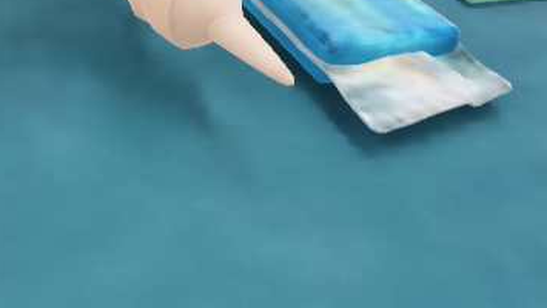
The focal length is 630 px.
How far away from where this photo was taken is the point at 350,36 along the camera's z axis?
0.405 ft

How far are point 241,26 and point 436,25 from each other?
5.2cm

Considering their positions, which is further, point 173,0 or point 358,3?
point 358,3

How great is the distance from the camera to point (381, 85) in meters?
0.12

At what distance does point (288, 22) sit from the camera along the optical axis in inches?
5.11

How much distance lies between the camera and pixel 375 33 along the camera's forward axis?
12.6 centimetres

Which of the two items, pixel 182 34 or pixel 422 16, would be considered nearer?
pixel 182 34

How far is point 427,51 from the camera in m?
0.13

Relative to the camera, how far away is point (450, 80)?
0.13m

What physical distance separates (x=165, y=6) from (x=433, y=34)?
0.196ft

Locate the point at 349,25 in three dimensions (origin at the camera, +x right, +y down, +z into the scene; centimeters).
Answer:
(1.5, -2.6, 12.7)

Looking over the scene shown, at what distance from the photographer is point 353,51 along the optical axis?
123 millimetres

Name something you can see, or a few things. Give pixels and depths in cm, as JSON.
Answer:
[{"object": "blue wrapped candy", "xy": [375, 74], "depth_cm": 12.5}]

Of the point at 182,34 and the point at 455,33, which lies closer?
the point at 182,34

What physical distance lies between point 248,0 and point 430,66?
0.04 metres

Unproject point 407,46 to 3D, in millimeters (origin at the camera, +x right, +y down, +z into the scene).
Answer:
(28, -22, 129)

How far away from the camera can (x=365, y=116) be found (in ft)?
0.37
